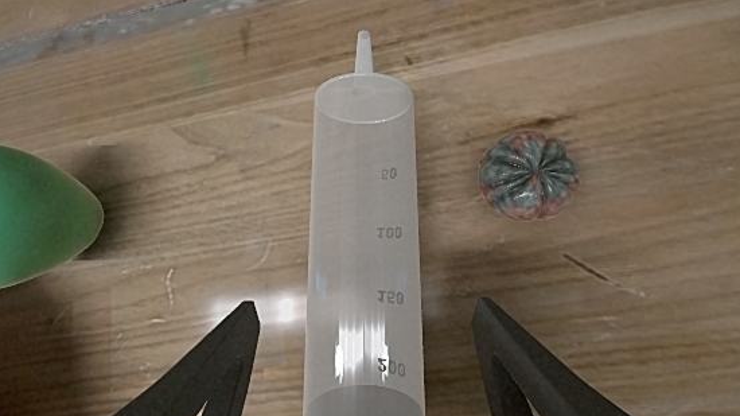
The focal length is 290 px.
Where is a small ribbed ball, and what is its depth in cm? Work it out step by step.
Location: (544, 179)
Opposite edges: (529, 130), (529, 220)
Span in the image = 220 − 130 = 90 px
Physical span ≈ 3.8 cm
Distance from the camera = focal length × physical span / span in the image = 290 × 3.8 / 90 = 12.2 cm
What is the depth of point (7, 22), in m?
0.21
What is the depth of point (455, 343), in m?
0.14
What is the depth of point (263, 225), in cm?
16.3
